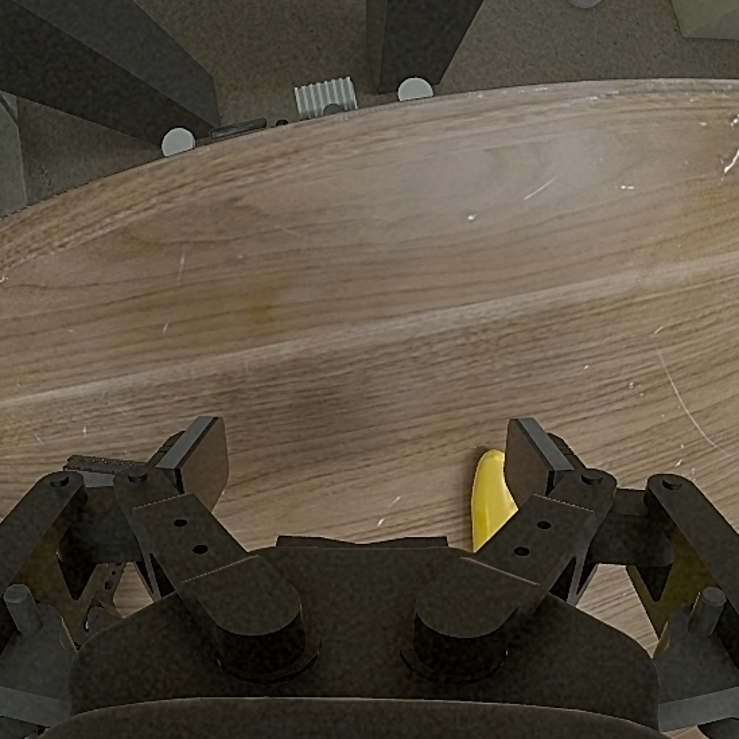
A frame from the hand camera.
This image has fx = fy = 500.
the point at (x=506, y=229) distance from lens	24.2 centimeters.
the point at (x=339, y=74) observed depth	97.9 centimeters.
estimated depth of the point at (x=177, y=563)	6.9 centimeters.
measured depth of the point at (x=664, y=349)	26.1 centimeters.
the point at (x=485, y=244) observed depth	24.5 centimeters.
closer one (the point at (x=8, y=80), the point at (x=522, y=421))	The point at (x=522, y=421).
range the point at (x=485, y=244) to the point at (x=8, y=80)	59.9 centimeters.
